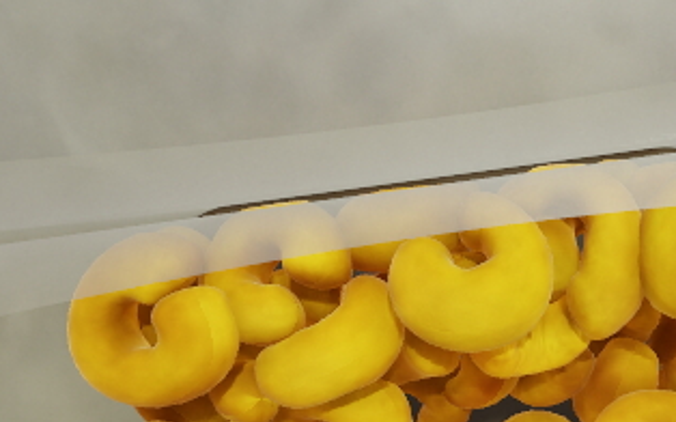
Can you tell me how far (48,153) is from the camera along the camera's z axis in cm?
18.4

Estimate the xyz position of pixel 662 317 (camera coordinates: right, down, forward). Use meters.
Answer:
(0.076, 0.025, 0.137)

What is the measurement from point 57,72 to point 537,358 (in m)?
0.139

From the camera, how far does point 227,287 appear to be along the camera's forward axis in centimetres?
12.9

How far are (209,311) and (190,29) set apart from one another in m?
0.083

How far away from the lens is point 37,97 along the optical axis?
18.3 cm

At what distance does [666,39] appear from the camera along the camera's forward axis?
0.482ft

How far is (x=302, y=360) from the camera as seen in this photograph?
0.123 metres

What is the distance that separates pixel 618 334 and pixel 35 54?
161 millimetres

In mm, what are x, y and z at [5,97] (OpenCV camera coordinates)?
(-81, -29, 185)

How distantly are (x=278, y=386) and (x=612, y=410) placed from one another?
0.066m

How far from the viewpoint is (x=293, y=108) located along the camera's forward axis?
0.169 meters

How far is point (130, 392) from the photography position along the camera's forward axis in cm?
12.4

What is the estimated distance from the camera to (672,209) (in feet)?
0.355

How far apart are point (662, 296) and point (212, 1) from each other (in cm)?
12.9

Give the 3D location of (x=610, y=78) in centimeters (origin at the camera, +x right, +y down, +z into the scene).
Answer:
(6.9, -3.4, 15.1)

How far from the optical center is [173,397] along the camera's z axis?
0.123 metres
